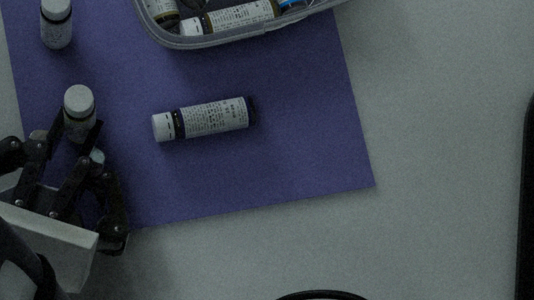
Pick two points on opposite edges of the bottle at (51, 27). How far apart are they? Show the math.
Physical size ≈ 2.3 cm
Endpoints: (40, 27), (71, 27)
Size in the image = 71 − 40 = 31 px
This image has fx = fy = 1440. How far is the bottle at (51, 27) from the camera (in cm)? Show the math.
Distance = focal length × physical size ÷ size in the image = 1440 × 2.3 ÷ 31 = 106.8 cm
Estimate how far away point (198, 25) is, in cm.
110.8
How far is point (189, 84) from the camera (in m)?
1.121
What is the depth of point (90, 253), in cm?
89.4
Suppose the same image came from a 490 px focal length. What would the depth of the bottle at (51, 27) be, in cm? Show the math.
Distance = focal length × physical size ÷ size in the image = 490 × 2.3 ÷ 31 = 36.4 cm
